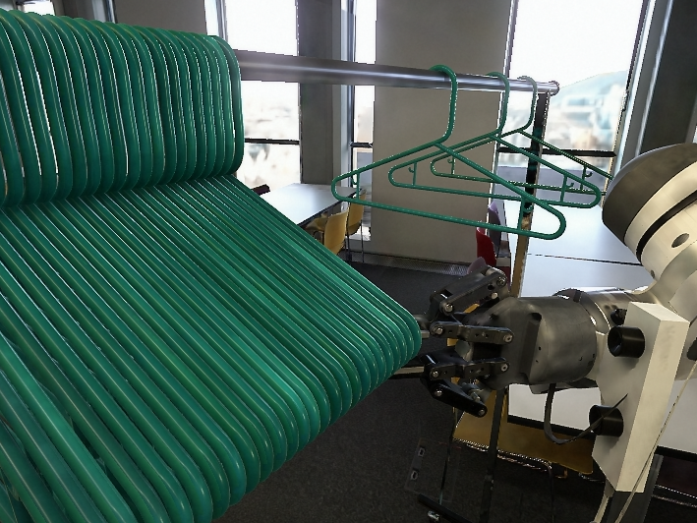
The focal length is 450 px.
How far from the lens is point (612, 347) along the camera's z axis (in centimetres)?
32.0

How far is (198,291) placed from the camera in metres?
0.273

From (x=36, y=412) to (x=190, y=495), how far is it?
2.86 inches

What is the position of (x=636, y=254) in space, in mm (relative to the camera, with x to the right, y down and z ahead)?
(257, -7, 405)

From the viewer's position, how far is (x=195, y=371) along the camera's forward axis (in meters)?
0.228

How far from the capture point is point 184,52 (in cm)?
33.2

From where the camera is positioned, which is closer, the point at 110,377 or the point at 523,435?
the point at 110,377

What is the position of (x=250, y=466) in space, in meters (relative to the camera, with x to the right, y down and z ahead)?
(-0.045, 0.094, 0.206)

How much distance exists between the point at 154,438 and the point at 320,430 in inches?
3.55

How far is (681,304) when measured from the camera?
1.184ft

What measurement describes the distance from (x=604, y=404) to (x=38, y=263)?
1.301ft

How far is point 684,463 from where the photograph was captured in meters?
1.547

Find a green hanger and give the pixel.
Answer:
(33, 397)

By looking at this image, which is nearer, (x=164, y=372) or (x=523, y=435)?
(x=164, y=372)

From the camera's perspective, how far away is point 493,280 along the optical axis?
1.147 ft

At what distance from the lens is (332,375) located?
0.851ft

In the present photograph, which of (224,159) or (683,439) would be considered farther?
(683,439)

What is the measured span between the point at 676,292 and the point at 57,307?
0.432 meters
